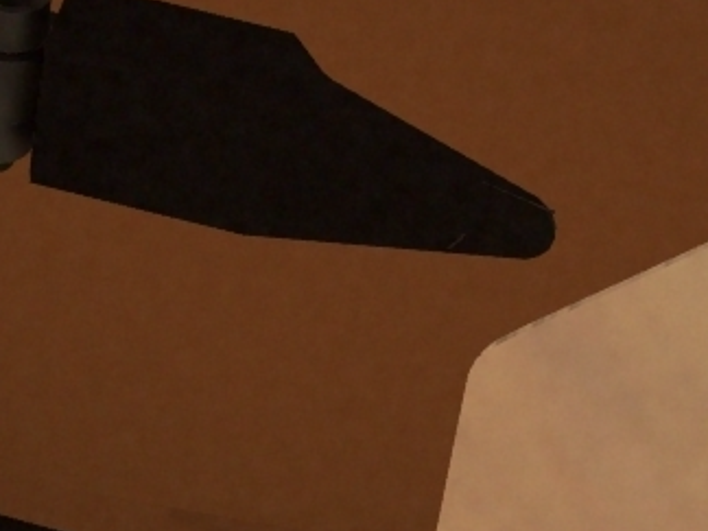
The spot at pixel [536, 186] vs the spot at pixel [521, 510]: is the first one nearer the camera?
1) Yes
2) No
Answer: 2
For this photo, is the spot at pixel [307, 164] or the spot at pixel [390, 62] closer to the camera?
1) the spot at pixel [307, 164]
2) the spot at pixel [390, 62]
Answer: 1
Say the depth of the spot at pixel [237, 422].
1) 139cm
2) 216cm
Answer: 2
